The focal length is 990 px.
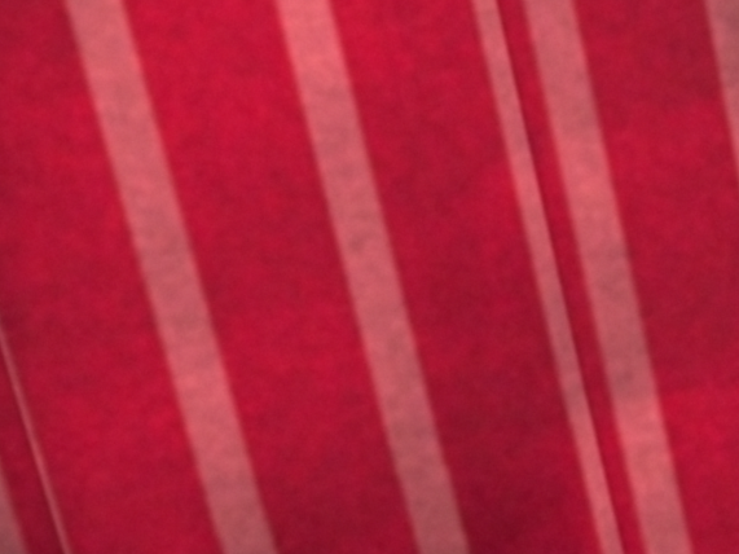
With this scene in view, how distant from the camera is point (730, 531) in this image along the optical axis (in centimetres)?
14.7

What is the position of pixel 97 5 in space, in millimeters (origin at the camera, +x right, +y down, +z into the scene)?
(-34, -34, 124)

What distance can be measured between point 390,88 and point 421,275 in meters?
0.03

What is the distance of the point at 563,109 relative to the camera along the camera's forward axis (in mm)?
137

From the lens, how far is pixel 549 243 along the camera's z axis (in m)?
0.14

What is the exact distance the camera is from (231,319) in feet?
0.43

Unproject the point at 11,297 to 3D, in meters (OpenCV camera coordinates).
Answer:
(-0.046, 0.003, 0.125)

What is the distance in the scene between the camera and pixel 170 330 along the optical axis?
0.424ft

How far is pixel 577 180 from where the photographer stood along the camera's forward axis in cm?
13.8

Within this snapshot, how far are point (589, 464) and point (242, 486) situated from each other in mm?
50

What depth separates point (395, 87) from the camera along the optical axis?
0.13 m

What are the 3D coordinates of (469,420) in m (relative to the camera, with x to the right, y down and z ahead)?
(0.014, 0.020, 0.138)

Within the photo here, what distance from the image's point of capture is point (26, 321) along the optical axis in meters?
0.13

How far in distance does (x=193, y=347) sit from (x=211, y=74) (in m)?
0.04

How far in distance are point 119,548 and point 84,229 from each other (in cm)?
4.3

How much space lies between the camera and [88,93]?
0.12 metres

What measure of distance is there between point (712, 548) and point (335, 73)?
89 mm

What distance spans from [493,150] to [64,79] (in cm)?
5.7
